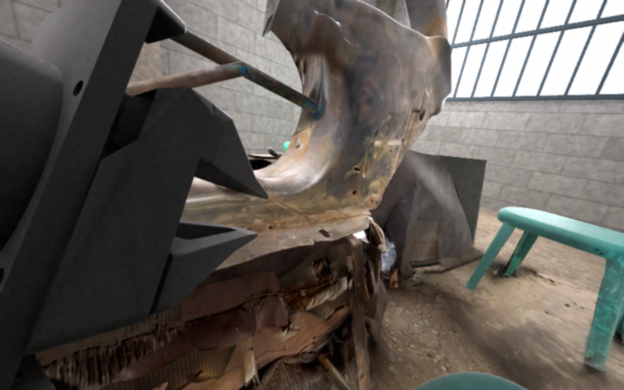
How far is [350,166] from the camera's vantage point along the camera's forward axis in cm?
45.9

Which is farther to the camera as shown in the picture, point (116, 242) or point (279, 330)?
point (279, 330)

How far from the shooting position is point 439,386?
0.21m

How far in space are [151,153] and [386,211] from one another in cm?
92.4

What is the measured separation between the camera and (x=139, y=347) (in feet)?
0.99

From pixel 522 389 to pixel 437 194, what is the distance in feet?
3.16

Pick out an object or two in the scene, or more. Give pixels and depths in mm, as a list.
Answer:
- green chair [594,236]: 750 mm
- brown debris [329,290]: 533 mm

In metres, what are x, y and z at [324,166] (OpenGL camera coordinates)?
(0.027, 0.062, -0.453)

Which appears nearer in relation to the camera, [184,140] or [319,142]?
[184,140]

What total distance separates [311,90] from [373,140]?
169 mm

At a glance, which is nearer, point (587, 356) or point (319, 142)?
point (319, 142)

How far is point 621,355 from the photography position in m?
0.79

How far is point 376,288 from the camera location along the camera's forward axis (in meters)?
0.66

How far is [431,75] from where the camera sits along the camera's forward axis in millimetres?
467

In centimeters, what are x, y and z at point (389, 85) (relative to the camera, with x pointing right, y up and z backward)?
(15.3, 21.6, -41.9)

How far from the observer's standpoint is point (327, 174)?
1.488 ft

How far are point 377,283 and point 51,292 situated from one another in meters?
0.74

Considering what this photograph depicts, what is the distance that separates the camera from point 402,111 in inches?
18.88
